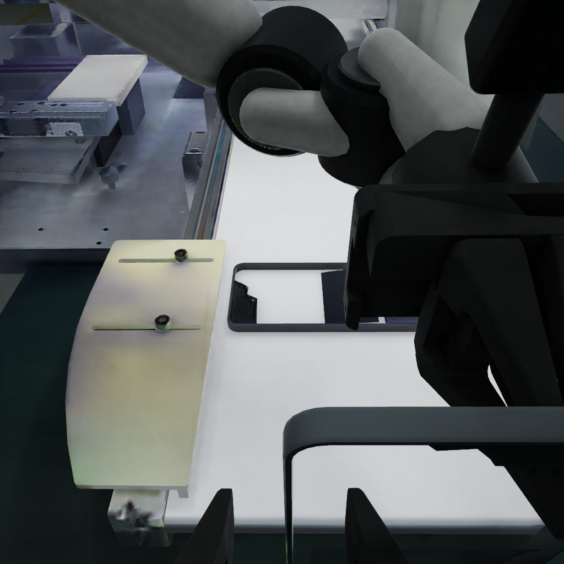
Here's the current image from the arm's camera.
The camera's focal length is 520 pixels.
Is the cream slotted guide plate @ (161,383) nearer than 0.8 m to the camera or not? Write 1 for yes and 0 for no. 1
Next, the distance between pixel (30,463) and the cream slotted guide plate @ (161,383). 0.175 m.
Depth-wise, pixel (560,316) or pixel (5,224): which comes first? Pixel (560,316).
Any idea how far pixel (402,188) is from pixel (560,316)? 0.063 m.
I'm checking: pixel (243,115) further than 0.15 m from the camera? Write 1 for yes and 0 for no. 1
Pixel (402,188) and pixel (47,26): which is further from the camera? Pixel (47,26).
